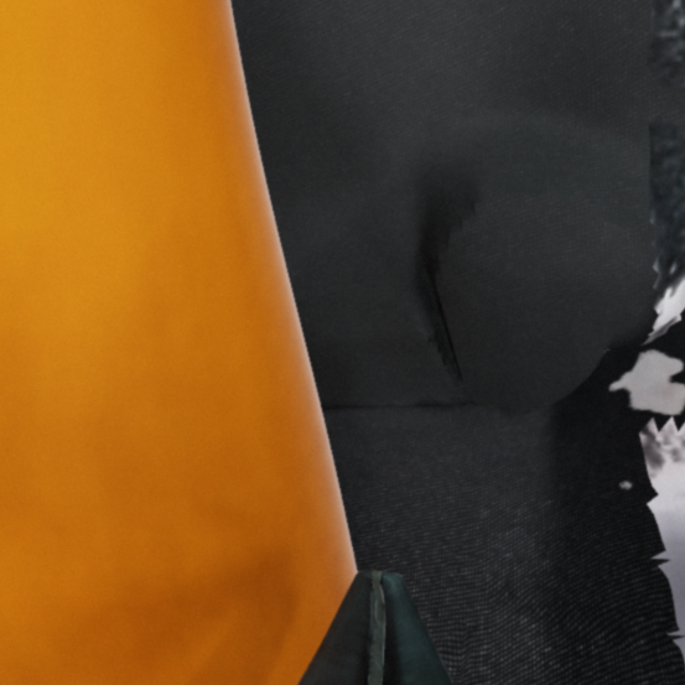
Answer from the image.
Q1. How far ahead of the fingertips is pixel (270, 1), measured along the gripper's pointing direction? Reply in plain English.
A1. I'd say 0.263 m.

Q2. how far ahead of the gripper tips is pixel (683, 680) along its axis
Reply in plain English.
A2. Pixel (683, 680) is 0.123 m ahead.

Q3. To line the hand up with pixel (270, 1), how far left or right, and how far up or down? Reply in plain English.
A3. Jog 0.051 m left and 0.112 m up.

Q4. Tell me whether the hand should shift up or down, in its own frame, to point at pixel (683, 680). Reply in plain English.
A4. It's down in the gripper's frame.

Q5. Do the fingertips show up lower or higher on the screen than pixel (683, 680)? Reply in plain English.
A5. The fingertips are higher in the image.

